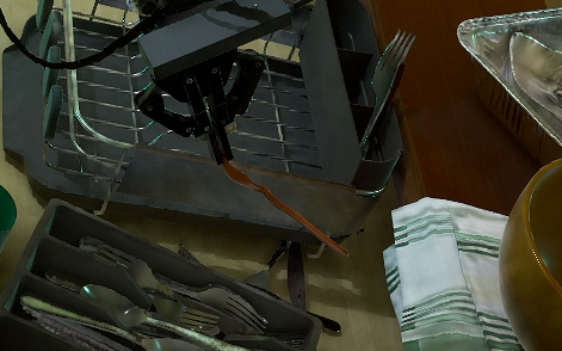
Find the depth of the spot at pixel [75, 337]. 6.0 feet
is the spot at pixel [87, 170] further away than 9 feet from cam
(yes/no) no
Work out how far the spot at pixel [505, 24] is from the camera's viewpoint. 7.2 feet
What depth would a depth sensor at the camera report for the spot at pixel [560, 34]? 7.4 feet
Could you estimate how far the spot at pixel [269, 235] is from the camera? 6.8 feet
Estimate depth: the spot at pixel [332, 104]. 6.9 feet
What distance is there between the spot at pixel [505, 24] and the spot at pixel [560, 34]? 0.3 feet
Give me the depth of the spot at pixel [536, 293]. 5.8 feet
